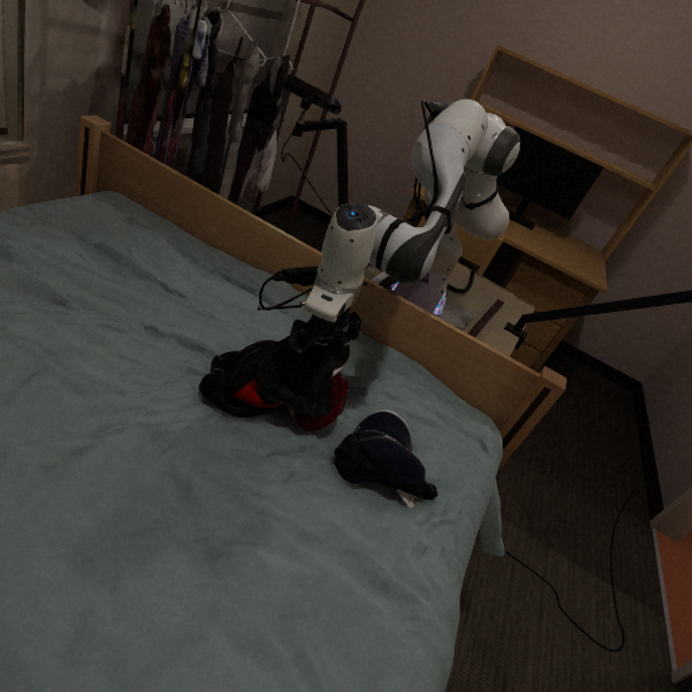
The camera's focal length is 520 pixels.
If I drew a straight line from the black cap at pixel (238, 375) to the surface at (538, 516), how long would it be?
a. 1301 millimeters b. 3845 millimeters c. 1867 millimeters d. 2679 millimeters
c
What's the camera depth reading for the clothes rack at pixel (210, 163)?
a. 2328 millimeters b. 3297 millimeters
a
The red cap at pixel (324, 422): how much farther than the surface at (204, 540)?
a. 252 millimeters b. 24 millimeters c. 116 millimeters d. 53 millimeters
a
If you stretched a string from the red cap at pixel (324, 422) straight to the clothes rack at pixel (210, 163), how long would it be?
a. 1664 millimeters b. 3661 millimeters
a
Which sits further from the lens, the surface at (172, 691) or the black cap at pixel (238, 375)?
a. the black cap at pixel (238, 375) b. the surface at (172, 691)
a
